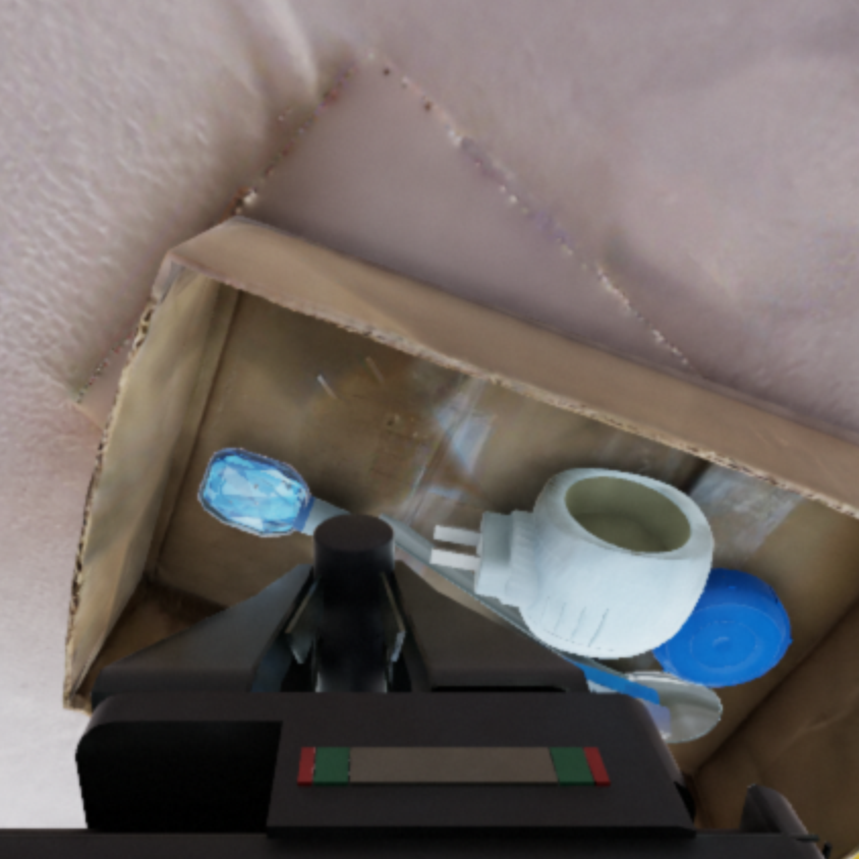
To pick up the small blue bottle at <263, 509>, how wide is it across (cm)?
3.9 cm
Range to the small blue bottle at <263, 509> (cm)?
26.6 cm
